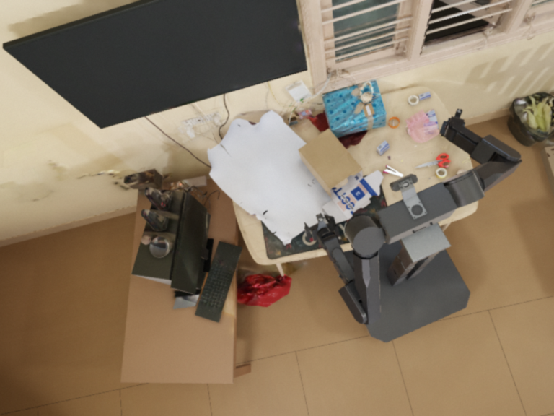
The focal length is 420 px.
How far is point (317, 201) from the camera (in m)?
2.089
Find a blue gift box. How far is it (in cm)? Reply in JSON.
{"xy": [342, 121], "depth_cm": 207.0}
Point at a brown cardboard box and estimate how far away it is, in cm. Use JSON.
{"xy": [324, 149], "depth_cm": 204.1}
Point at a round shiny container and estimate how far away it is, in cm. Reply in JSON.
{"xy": [160, 245], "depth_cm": 202.1}
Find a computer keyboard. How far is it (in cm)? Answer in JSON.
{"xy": [205, 308], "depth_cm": 234.0}
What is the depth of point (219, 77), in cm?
170.1
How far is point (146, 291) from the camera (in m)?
2.448
